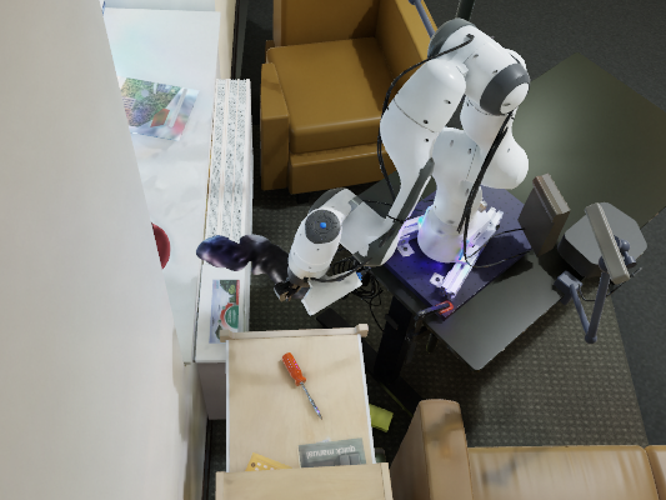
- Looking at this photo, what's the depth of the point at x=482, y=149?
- 5.2 feet.
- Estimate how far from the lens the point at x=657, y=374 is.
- 8.8 feet.
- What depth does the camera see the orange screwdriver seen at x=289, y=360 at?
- 5.9 feet.
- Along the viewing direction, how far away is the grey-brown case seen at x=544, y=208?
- 6.1 feet.
